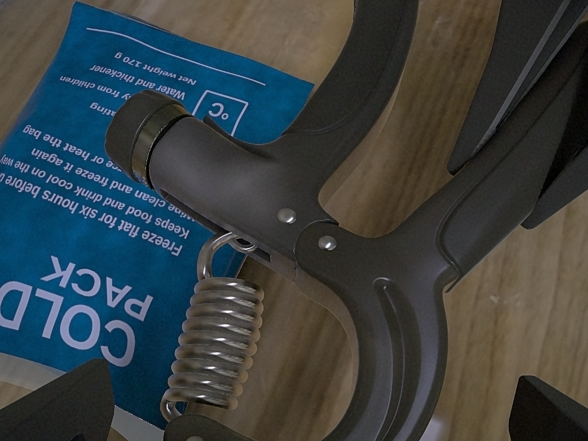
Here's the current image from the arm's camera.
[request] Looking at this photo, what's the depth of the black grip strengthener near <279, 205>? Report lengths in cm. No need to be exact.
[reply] 12 centimetres
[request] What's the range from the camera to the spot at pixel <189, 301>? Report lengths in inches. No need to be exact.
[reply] 8 inches
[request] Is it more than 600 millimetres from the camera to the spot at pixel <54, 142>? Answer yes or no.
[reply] no
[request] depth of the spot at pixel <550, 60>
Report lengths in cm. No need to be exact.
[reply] 14 centimetres
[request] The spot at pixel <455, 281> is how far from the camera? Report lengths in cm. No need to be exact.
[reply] 13 centimetres
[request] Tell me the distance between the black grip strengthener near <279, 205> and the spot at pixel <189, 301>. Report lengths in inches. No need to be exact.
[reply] 4 inches
